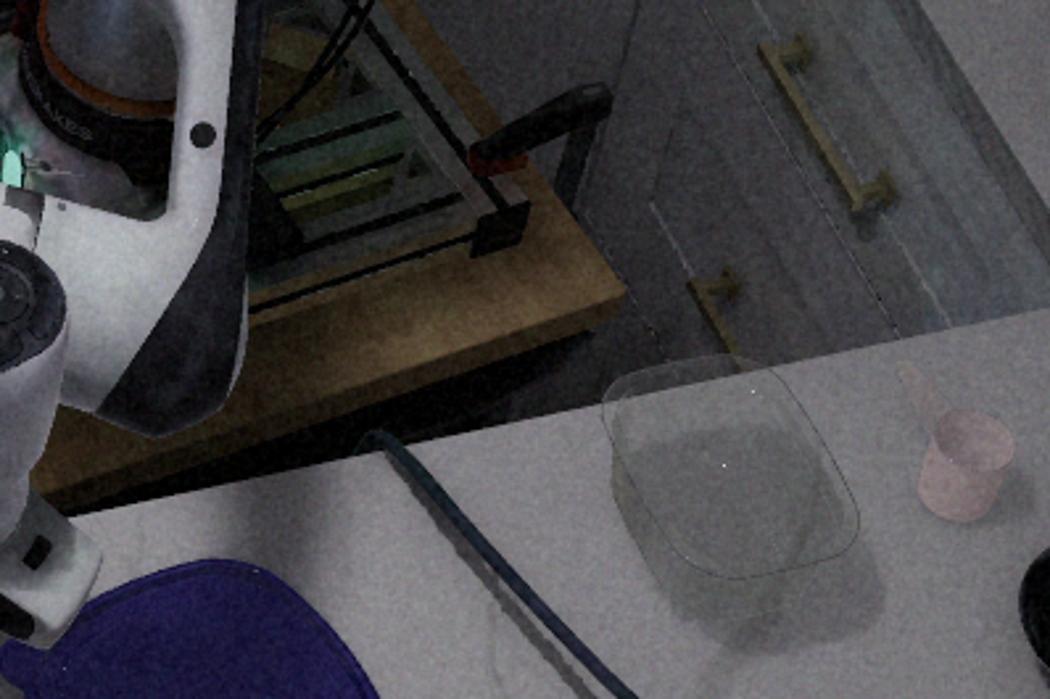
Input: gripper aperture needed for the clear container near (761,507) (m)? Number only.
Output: 0.12
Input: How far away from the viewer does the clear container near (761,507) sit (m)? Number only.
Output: 2.88
